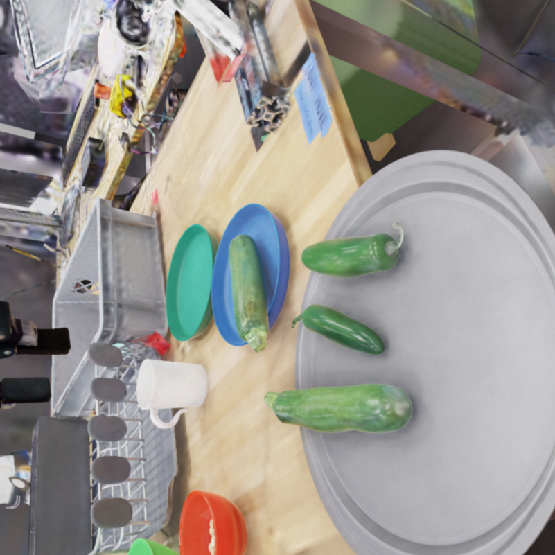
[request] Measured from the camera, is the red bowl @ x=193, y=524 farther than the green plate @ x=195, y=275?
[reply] no
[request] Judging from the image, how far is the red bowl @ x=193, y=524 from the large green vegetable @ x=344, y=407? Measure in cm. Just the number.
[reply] 35.3
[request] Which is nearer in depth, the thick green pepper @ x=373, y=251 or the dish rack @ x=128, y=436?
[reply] thick green pepper
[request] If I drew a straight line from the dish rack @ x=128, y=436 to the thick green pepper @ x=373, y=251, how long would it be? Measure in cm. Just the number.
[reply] 70.8
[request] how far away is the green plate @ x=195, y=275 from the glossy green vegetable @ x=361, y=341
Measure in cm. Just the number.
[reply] 46.1
